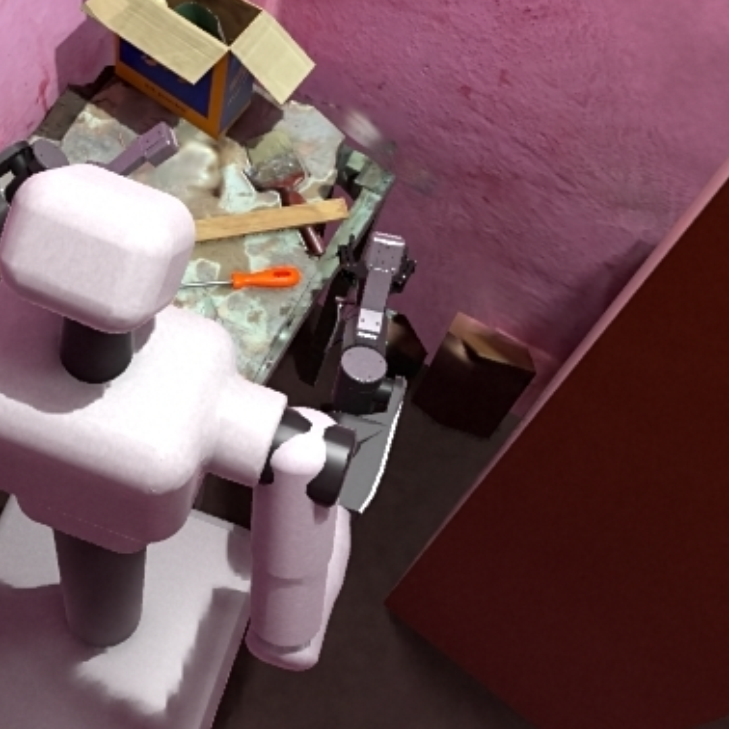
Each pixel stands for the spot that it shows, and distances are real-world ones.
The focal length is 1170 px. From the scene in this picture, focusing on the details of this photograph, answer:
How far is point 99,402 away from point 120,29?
78.3 centimetres

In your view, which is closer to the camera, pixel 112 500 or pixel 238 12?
pixel 112 500

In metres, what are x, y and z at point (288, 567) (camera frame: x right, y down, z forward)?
(-0.080, 0.213, 1.234)

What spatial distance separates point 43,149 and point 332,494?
0.647 metres

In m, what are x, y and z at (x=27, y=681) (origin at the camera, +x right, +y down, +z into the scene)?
(-0.560, 0.530, 1.936)

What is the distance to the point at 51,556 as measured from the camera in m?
2.030

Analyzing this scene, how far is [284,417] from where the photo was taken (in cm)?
116.2

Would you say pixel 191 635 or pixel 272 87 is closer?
pixel 272 87

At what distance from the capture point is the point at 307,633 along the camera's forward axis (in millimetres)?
1324

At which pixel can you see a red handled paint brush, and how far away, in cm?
[280,180], 186.1 cm

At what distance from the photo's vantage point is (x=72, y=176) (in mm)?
973

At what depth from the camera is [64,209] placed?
950mm

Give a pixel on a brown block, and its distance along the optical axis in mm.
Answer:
(459,398), 2421 mm

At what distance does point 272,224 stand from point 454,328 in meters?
0.568

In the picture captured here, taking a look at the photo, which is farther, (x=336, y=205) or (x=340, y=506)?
(x=336, y=205)

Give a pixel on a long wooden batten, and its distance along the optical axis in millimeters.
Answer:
(332, 215), 1840 millimeters

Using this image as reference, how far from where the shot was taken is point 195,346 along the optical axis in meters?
1.139

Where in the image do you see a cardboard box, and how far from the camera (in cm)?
(162, 51), 166.2 cm

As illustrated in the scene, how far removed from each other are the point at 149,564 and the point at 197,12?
3.119ft

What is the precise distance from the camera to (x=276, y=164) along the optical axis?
6.142ft

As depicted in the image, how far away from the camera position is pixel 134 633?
2003 mm
